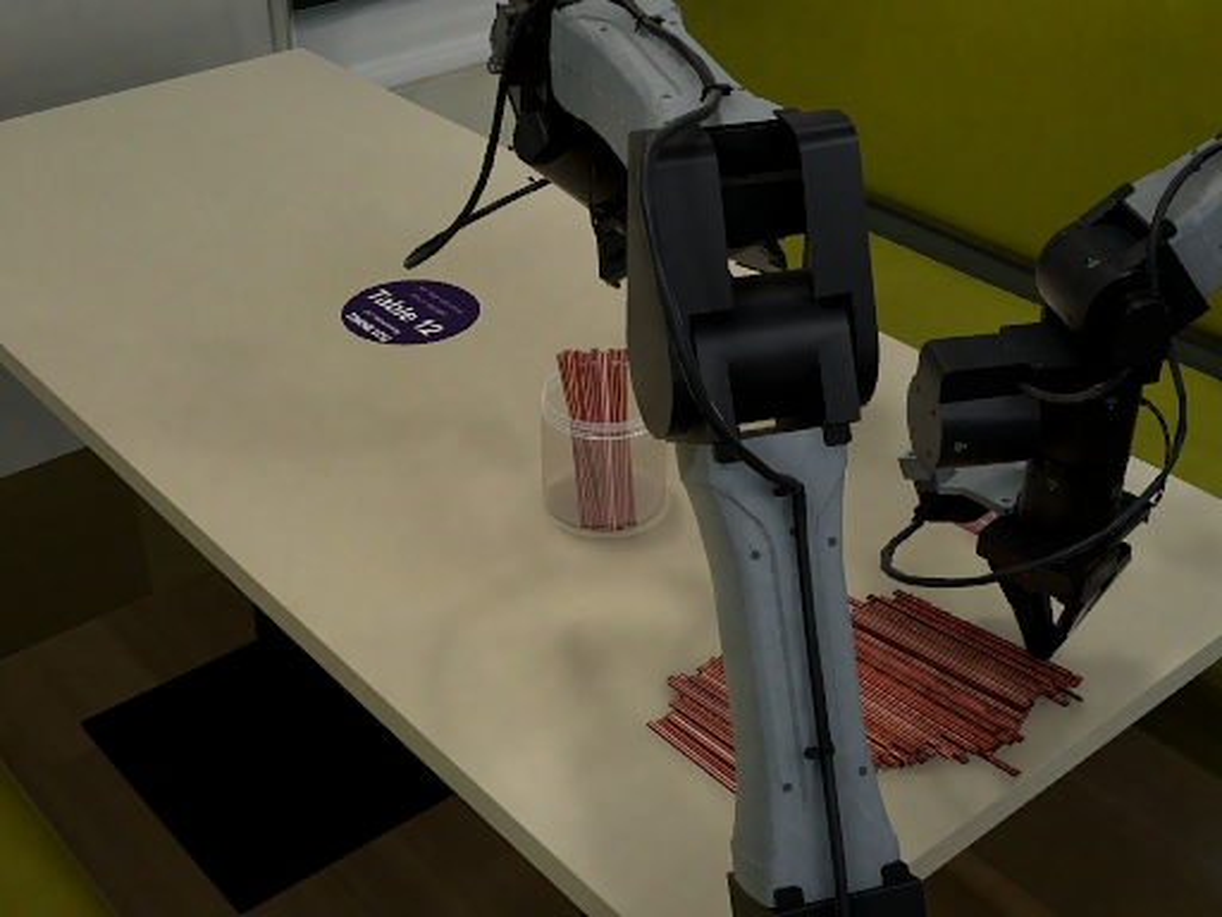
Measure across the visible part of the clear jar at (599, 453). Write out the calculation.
Real span ≈ 8.8 cm
Edge pixels: (542, 455), (665, 451)
Span in pixels = √((665 - 542)² + (455 - 451)²) = 123 px
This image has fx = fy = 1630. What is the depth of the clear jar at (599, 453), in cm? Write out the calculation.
Depth = focal length × real span / span in pixels = 1630 × 8.8 / 123 = 116.6 cm
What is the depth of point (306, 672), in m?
1.960
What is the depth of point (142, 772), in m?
1.991
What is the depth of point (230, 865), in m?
1.866
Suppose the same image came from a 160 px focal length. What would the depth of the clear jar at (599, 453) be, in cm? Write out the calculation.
Depth = focal length × real span / span in pixels = 160 × 8.8 / 123 = 11.4 cm
